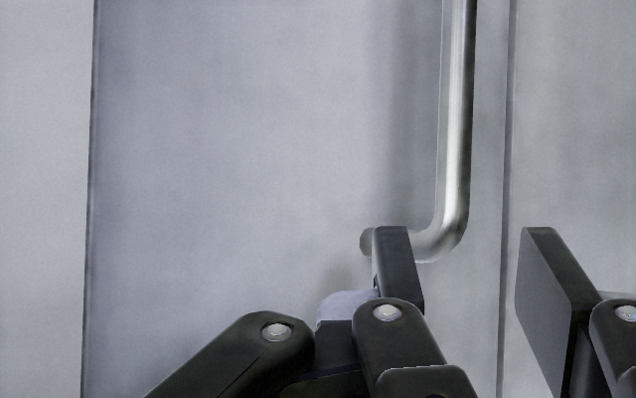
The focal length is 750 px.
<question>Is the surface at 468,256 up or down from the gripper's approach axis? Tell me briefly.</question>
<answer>It's down in the gripper's frame.</answer>
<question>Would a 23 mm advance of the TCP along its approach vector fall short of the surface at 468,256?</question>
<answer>Yes</answer>
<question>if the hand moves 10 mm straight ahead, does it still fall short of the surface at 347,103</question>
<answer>Yes</answer>
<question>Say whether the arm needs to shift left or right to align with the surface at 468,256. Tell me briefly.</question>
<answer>Right!</answer>
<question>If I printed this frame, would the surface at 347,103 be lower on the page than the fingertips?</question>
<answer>No.</answer>
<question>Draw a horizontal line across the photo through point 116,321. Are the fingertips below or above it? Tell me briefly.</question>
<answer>In the photo, the fingertips are above point 116,321.</answer>
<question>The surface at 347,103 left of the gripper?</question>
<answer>Yes</answer>
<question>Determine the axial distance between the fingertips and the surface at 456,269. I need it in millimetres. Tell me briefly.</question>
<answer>Roughly 47 mm ahead of the tips.</answer>
